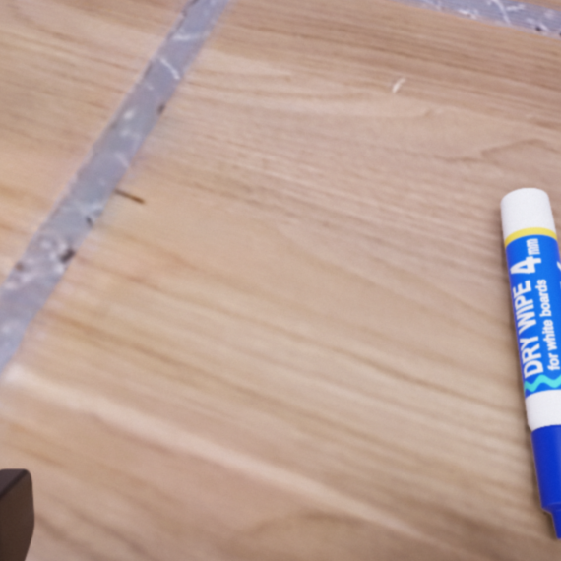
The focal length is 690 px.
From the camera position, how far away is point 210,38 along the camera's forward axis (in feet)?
1.046

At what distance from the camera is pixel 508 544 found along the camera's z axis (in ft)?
0.708

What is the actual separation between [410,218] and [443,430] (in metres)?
0.085

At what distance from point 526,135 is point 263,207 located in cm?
11.8

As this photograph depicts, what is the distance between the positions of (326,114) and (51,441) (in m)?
0.173

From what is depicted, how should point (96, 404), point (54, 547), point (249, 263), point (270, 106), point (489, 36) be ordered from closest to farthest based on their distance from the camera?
point (54, 547) < point (96, 404) < point (249, 263) < point (270, 106) < point (489, 36)

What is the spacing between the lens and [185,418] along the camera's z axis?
0.759ft

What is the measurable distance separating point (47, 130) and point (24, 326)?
92 millimetres

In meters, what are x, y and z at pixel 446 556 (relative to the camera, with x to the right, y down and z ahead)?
(0.050, 0.084, 0.214)

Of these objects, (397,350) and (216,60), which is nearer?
(397,350)

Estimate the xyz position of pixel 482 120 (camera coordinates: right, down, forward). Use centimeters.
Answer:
(8.7, -6.9, 29.9)

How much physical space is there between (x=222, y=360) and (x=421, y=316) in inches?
2.91

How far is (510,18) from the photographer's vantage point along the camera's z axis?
13.02 inches

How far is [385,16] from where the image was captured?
0.329 m

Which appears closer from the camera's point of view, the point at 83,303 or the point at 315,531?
the point at 315,531

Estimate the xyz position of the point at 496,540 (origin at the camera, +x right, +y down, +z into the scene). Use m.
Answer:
(0.066, 0.080, 0.216)

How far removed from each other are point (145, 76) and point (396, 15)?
0.124 metres

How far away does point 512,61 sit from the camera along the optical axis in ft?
1.039

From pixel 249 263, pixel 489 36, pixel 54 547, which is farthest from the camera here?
pixel 489 36

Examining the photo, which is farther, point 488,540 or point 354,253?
point 354,253

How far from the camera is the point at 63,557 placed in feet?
0.688

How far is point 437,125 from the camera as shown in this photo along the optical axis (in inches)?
11.68

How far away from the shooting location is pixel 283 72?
31.0 centimetres
